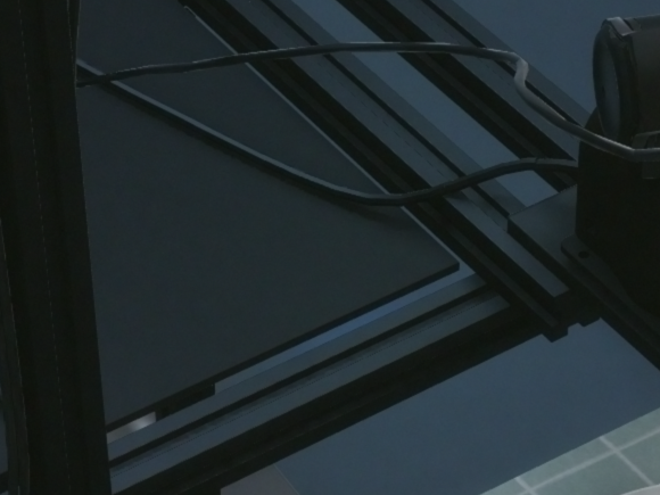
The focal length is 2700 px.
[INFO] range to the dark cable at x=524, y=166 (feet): 4.3
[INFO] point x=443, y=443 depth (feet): 7.5
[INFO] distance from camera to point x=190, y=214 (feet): 4.5
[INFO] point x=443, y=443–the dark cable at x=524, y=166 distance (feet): 3.2
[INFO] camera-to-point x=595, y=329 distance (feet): 7.8
